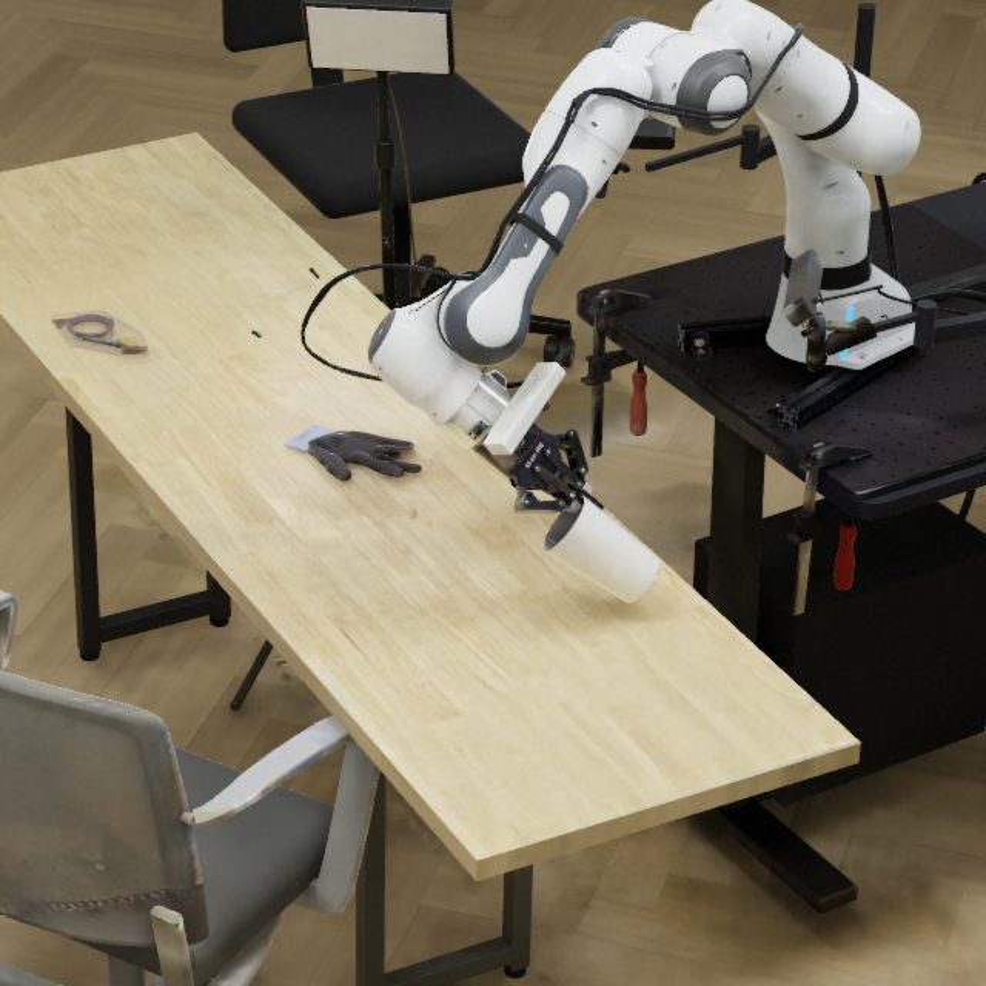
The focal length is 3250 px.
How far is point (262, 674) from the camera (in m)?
5.14
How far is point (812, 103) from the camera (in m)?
4.13
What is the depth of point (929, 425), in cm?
430.7
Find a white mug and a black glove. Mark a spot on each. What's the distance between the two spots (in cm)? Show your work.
White mug: pixel (592, 544), depth ≈ 397.6 cm
Black glove: pixel (345, 449), depth ≈ 437.3 cm
Difference across the image ≈ 34.2 cm
Depth difference = 437.3 − 397.6 = 39.7 cm
Straight-line distance = √(difference across the image² + depth difference²) = √(34.2² + 39.7²) = 52.4 cm
